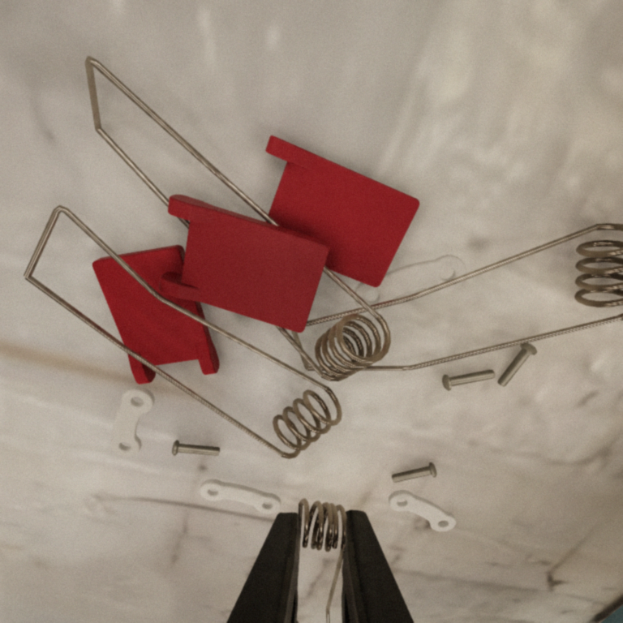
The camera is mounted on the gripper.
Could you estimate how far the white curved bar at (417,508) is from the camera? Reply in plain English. 10.3 centimeters, roughly.
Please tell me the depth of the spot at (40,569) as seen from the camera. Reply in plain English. Depth: 12.4 centimeters.
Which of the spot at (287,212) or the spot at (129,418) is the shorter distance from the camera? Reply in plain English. Pretty sure it's the spot at (287,212).
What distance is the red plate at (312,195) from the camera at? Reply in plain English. The red plate at (312,195) sits about 6.6 centimeters away.
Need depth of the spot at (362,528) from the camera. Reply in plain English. About 8.3 centimeters.
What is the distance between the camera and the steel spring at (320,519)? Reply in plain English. The camera is 8.5 centimeters from the steel spring at (320,519).
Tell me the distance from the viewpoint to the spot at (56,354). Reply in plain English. Estimated at 8.4 centimeters.
